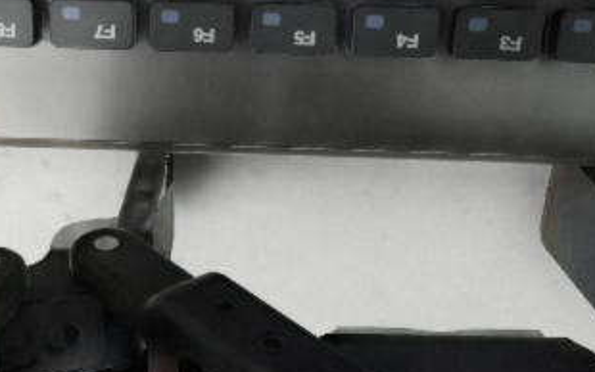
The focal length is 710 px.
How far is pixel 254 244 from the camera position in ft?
0.58

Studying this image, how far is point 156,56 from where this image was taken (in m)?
0.13

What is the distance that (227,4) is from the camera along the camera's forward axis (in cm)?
12.6

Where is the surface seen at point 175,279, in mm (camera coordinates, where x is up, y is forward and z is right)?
(-14, 106, -18)

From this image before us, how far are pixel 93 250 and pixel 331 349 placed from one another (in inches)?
1.74

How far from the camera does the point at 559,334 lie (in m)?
0.20

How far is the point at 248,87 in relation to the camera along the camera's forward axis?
0.444 ft

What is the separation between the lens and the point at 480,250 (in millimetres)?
182

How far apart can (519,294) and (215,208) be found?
0.258 feet

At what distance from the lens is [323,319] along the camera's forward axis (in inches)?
7.39

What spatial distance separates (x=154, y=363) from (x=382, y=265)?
0.09 m

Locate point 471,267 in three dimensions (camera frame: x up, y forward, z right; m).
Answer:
(-0.019, 0.184, 0.041)

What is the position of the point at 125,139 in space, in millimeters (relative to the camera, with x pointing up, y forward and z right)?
(9, 136, -34)

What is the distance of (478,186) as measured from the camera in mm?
174

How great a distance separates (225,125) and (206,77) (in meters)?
0.01

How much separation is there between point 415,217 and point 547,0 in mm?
61

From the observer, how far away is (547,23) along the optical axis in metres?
0.14
